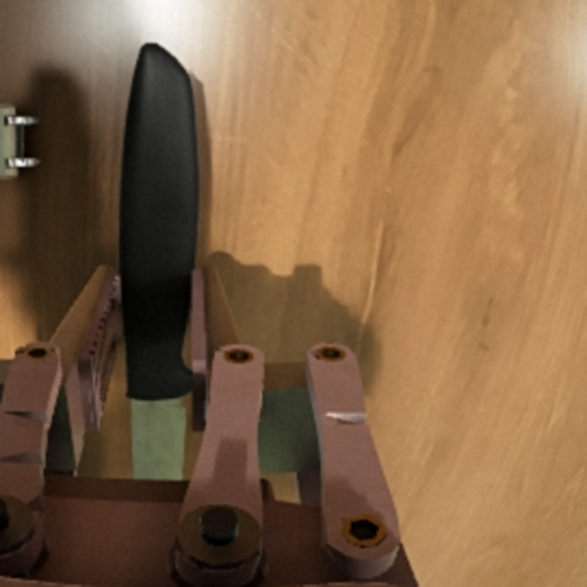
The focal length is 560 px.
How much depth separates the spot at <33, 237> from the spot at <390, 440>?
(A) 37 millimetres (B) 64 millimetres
B
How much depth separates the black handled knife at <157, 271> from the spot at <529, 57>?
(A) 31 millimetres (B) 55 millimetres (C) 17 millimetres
A
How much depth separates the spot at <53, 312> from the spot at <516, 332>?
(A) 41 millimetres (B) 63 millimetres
A
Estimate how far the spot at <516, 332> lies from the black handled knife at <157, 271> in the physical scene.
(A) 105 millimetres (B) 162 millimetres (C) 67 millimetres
B
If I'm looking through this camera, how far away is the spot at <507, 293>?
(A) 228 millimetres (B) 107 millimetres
A
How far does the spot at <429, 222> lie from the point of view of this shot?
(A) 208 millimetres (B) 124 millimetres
A
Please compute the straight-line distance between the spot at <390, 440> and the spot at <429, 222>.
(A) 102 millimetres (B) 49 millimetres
A
